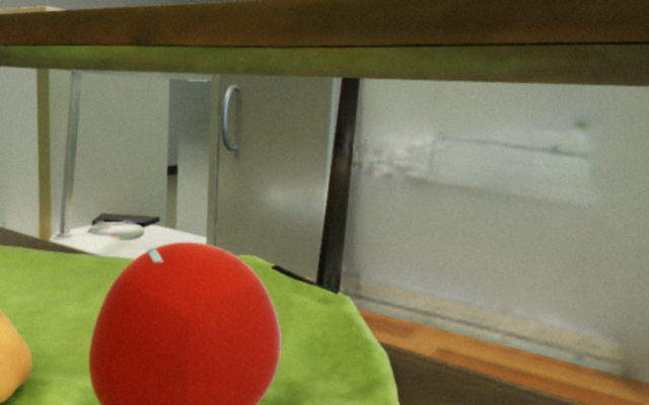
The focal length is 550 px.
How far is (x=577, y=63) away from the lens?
166 millimetres

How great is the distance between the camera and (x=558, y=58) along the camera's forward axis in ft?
0.516

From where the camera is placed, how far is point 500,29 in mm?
139

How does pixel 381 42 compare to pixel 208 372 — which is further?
pixel 381 42

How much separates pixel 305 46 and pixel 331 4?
0.048ft

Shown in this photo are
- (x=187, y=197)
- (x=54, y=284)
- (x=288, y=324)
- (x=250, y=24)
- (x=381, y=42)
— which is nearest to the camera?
(x=381, y=42)

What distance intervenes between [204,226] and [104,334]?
4.409 ft

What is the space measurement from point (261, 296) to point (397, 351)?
0.093 m

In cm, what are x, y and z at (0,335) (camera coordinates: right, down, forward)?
(-9.7, 4.0, 16.3)

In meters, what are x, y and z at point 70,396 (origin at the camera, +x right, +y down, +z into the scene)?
(-0.077, 0.059, 0.164)

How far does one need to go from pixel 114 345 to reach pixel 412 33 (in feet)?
0.372

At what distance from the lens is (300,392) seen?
178 mm

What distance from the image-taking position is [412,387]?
0.192m

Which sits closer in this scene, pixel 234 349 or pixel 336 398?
pixel 234 349

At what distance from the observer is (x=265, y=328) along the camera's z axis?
144 mm

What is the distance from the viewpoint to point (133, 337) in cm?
13.1

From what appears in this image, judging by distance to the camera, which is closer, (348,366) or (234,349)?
(234,349)

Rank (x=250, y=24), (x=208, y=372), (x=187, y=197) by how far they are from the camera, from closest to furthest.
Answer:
(x=208, y=372), (x=250, y=24), (x=187, y=197)

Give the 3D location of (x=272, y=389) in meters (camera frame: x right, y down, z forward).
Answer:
(-0.017, 0.061, 0.178)

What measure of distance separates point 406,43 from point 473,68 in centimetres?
5.9

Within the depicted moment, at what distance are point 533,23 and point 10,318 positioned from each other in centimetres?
21.6

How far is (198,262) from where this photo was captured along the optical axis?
0.143m

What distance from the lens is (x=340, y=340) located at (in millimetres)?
214
